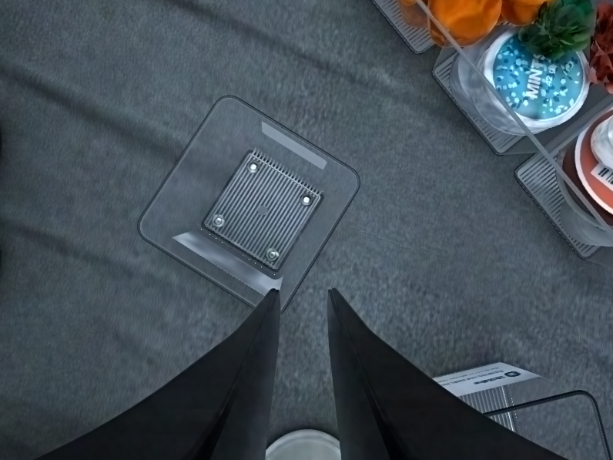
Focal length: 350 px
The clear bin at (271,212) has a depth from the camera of 28.4 centimetres.
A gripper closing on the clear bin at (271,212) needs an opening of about 10.3 centimetres.
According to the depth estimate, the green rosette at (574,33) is 24.6 centimetres from the camera.
